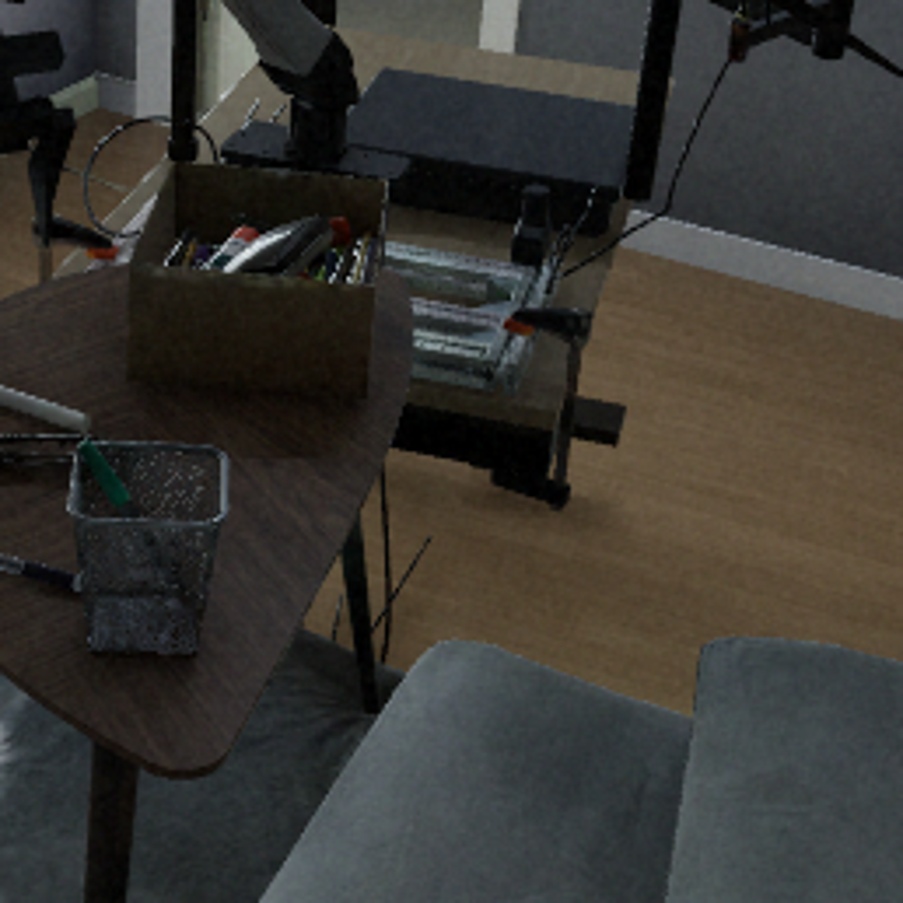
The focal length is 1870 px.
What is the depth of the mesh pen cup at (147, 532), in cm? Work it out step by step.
True size ≈ 13.6 cm
Edges: (147, 445), (147, 657)
Size in pixels = 657 − 445 = 212 px
Depth = focal length × true size / size in pixels = 1870 × 13.6 / 212 = 120.0 cm
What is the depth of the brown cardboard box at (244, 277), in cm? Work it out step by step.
True size ≈ 19.9 cm
Edges: (130, 268), (377, 289)
Size in pixels = √((377 − 130)² + (289 − 268)²) = 248 px
Depth = focal length × true size / size in pixels = 1870 × 19.9 / 248 = 150.1 cm
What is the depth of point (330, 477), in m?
1.426
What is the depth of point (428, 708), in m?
1.692
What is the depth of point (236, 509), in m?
1.374
